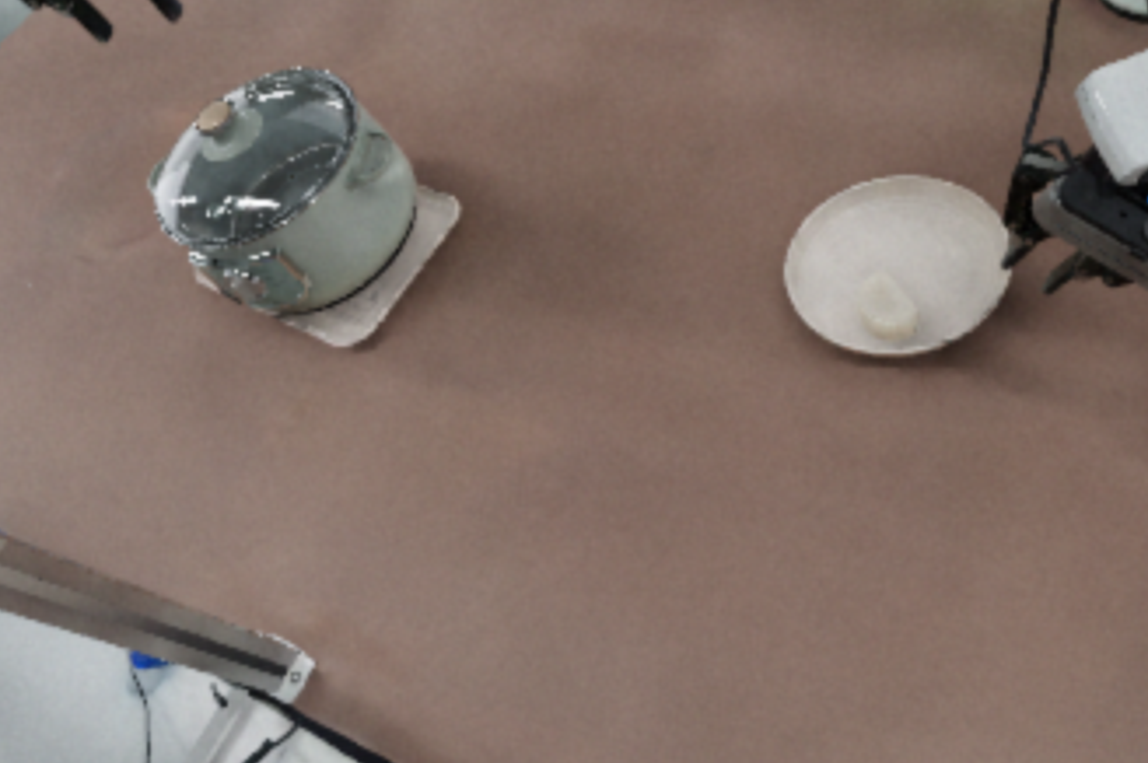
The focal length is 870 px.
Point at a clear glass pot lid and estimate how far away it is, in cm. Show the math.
Pixel: (292, 110)
Edge pixels: (173, 234), (326, 80)
Apparent size = sqrt((326 - 173)^2 + (234 - 80)^2) = 217 px
Actual size ≈ 22.3 cm
Depth = focal length * actual size / apparent size = 870 * 22.3 / 217 = 89.4 cm
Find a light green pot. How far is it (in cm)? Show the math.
Pixel: (327, 246)
Edge pixels: (224, 294), (380, 126)
Apparent size = sqrt((380 - 224)^2 + (294 - 126)^2) = 229 px
Actual size ≈ 24.6 cm
Depth = focal length * actual size / apparent size = 870 * 24.6 / 229 = 93.5 cm
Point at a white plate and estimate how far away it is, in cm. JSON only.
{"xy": [859, 243], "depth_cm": 83.6}
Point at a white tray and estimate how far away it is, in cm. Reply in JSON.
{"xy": [439, 215], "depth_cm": 101.1}
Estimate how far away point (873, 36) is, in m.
0.970
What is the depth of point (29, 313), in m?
1.131
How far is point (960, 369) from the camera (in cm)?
75.4
